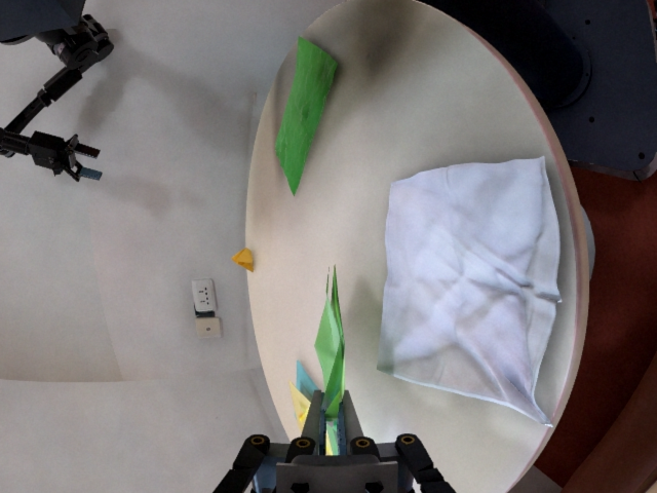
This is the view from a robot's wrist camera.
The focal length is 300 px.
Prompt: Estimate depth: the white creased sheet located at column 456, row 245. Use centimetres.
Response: 17.8cm.

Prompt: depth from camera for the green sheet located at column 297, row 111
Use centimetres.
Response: 43.4cm.

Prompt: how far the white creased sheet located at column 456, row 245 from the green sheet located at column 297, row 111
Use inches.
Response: 13.9in.

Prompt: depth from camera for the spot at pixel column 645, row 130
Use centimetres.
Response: 28.7cm.

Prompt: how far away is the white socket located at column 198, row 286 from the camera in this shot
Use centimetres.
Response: 95.9cm.

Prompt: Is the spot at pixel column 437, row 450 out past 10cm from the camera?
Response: Yes.

